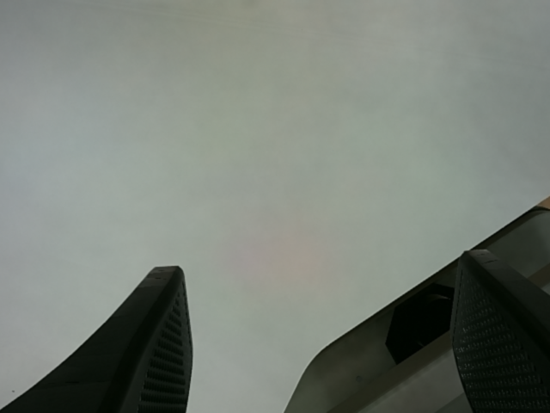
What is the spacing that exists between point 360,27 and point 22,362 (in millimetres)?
262

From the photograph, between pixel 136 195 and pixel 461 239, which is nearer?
pixel 136 195

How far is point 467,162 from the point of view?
376 mm

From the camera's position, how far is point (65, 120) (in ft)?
1.079

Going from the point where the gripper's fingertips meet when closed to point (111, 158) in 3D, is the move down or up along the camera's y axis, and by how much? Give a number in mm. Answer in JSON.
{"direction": "up", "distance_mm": 43}

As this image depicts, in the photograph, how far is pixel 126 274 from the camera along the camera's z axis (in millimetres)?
338

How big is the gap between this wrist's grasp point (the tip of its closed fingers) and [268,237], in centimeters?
23.1

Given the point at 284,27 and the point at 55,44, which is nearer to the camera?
the point at 55,44

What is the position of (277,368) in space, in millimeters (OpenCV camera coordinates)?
(1, 93, 357)

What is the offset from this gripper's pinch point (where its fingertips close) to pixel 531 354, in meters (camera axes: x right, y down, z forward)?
(0.027, 0.003, -0.036)

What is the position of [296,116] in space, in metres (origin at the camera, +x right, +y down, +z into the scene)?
(0.013, -0.051, 0.354)

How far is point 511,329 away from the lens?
0.304ft

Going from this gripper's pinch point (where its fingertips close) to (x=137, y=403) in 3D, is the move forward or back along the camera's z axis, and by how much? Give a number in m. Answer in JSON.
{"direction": "back", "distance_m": 0.040}

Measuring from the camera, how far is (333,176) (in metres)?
0.360

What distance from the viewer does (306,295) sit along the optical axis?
1.178 ft

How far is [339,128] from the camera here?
0.359m

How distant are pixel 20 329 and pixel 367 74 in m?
0.237

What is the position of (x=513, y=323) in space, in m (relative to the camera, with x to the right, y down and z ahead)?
(0.036, 0.017, 0.092)

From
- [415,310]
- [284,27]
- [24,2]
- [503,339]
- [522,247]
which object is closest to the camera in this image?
[503,339]

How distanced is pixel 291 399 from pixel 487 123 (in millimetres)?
496

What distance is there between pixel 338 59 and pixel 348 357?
19.90 inches

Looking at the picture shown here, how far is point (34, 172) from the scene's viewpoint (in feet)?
1.072

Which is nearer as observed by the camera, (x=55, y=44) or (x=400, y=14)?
(x=55, y=44)

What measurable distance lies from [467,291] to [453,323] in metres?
0.013

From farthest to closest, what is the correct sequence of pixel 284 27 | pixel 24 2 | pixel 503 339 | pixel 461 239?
1. pixel 461 239
2. pixel 284 27
3. pixel 24 2
4. pixel 503 339

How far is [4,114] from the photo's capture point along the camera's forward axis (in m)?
0.323
